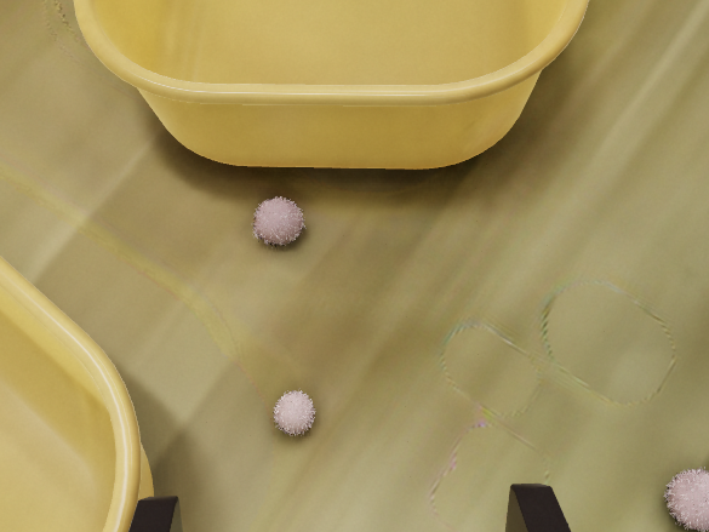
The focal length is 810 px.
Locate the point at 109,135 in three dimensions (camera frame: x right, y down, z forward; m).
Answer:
(-0.097, -0.052, 0.320)

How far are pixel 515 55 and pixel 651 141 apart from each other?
60 millimetres

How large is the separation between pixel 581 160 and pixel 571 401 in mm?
92

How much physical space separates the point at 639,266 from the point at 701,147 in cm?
5.5

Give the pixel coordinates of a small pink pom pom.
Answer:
[270,221]

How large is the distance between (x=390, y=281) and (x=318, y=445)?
63 mm

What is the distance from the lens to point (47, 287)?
11.53 inches

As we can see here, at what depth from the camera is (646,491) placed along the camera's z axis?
254 millimetres

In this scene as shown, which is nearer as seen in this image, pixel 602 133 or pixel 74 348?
pixel 74 348

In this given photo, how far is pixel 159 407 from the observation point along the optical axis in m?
0.27

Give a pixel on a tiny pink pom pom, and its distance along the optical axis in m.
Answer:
(289, 412), 0.258 m

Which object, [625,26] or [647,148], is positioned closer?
[647,148]

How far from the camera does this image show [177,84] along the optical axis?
24.5 centimetres

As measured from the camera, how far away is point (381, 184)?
0.30 m

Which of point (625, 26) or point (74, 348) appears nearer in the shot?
point (74, 348)

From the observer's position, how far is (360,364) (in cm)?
27.6

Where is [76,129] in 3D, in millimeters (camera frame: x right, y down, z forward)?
(-111, -55, 322)

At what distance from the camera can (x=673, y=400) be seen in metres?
0.27

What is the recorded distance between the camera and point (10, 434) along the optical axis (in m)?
0.27
